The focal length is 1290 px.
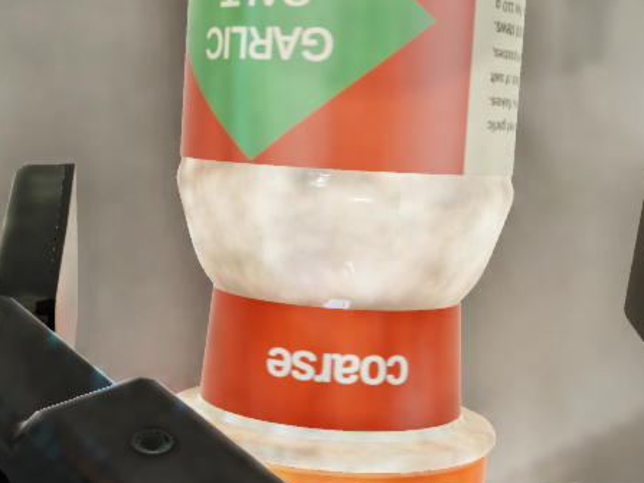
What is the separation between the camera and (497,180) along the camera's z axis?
0.165 metres

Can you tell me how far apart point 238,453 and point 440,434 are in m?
0.078

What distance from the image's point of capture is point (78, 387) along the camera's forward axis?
0.106m

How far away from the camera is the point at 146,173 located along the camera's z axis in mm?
195

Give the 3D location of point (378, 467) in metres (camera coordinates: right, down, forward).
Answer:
(0.007, 0.027, 0.158)

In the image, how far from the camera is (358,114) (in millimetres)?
154

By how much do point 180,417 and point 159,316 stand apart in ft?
0.334

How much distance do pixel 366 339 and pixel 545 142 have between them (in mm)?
58

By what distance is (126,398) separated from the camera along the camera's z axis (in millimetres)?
98

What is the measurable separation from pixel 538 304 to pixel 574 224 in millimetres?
14

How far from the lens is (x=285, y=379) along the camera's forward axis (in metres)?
0.162

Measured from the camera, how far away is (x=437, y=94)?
0.511 ft

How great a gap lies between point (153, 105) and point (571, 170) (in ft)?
0.214

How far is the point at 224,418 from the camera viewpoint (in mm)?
167

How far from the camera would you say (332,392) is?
0.161 m

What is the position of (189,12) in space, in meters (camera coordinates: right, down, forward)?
(-0.017, -0.030, 0.169)

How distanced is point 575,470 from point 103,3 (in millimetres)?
104

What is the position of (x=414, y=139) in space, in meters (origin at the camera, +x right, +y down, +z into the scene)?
(0.011, -0.012, 0.155)
